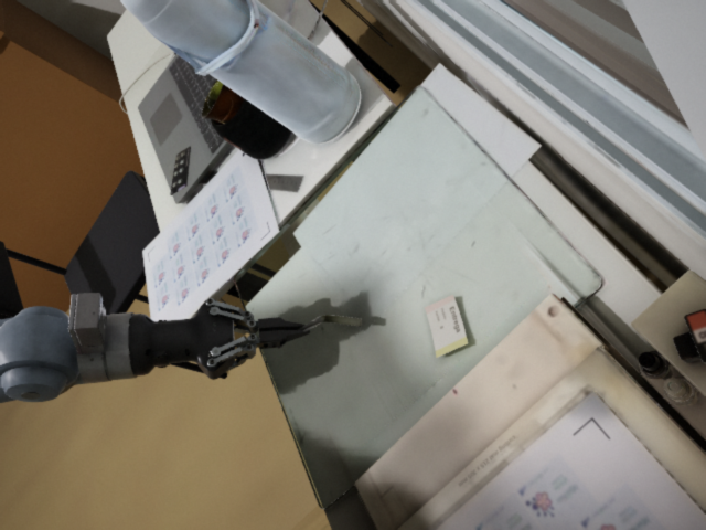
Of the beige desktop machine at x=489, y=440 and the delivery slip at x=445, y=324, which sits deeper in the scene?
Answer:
delivery slip
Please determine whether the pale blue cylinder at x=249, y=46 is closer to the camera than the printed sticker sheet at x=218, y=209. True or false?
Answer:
True.
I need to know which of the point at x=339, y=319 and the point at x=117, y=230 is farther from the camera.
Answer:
point at x=117, y=230
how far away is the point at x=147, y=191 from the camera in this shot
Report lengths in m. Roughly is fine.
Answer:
1.82
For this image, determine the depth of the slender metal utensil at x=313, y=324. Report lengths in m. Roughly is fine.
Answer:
0.73
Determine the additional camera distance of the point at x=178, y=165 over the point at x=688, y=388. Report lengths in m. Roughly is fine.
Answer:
0.69
